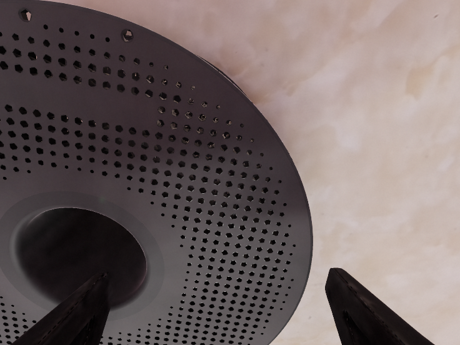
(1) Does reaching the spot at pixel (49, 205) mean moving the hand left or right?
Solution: left
